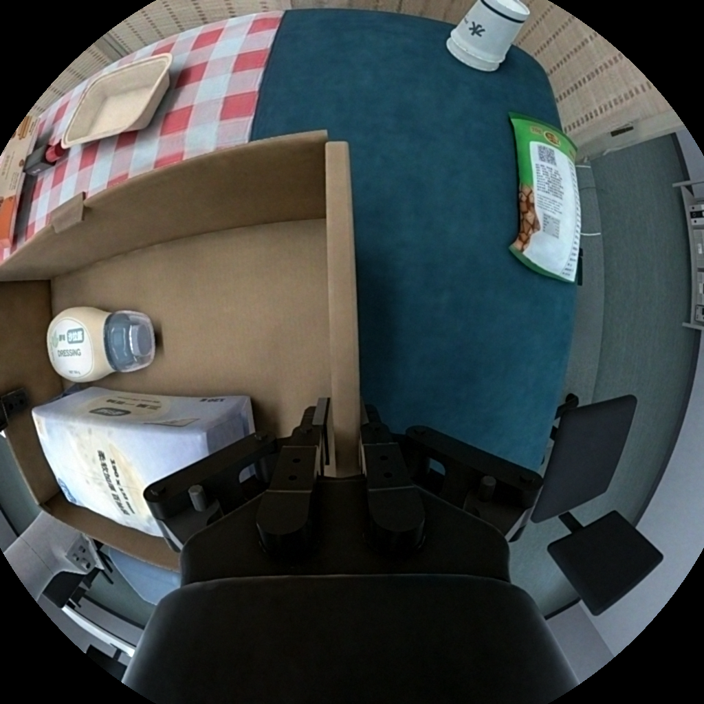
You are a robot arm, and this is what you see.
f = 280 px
For alignment with the white cup at (484, 67), is a left correction of the hand required?
no
For alignment with the beige food tray at (141, 118), is a left correction of the hand required?
yes
For alignment with the cream sauce bottle at (84, 353), is a left correction of the hand required?
yes
What distance separates the cream sauce bottle at (84, 353) from the camera? Roughly is fine.
0.16 m
How far from the camera would you say the white cup at (484, 67) is? Roughly is fine.
0.19 m
Estimate the distance between the camera and the beige food tray at (141, 118). Roughly is fine.
0.17 m
